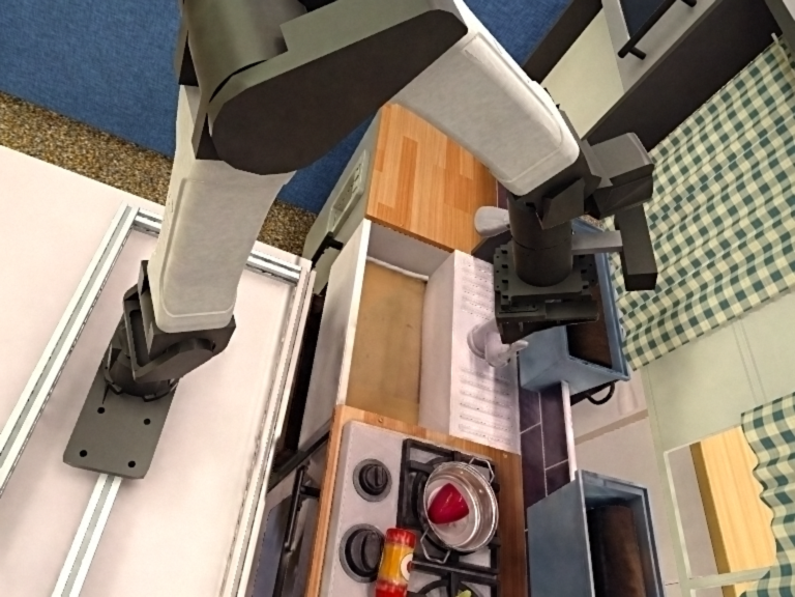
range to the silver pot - 0.677 m.
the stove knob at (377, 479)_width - 0.034 m.
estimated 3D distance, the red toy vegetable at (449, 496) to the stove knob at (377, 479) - 0.083 m.
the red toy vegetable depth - 0.637 m.
